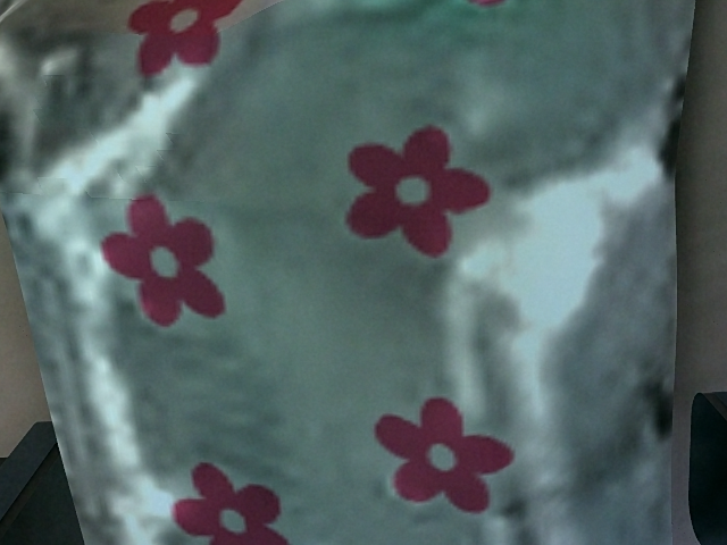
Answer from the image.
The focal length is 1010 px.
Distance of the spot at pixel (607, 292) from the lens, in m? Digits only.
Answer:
0.128
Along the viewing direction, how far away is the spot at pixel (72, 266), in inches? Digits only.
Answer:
4.4
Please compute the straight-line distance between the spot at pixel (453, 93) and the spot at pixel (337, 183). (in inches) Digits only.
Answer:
0.6
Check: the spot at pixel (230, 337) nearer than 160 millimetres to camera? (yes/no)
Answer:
Yes
